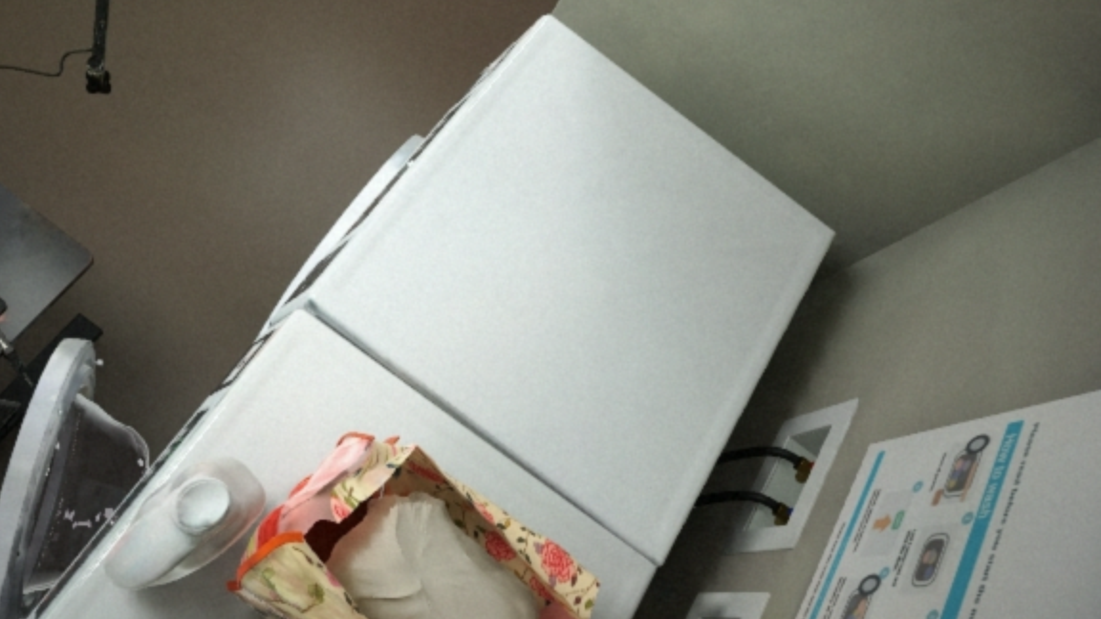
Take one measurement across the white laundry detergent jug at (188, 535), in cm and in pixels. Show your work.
Real span ~ 9.8 cm
Edge pixels: (153, 491), (209, 561)
Span in the image = sqrt((209 - 153)**2 + (561 - 491)**2) = 90 px
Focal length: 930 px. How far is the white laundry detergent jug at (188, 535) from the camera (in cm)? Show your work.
Depth = focal length * real span / span in the image = 930 * 9.8 / 90 = 101.3 cm
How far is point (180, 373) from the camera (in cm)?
234.6
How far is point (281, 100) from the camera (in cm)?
268.6
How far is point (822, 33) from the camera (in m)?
1.492
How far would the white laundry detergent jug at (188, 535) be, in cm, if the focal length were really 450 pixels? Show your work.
Depth = focal length * real span / span in the image = 450 * 9.8 / 90 = 49.0 cm
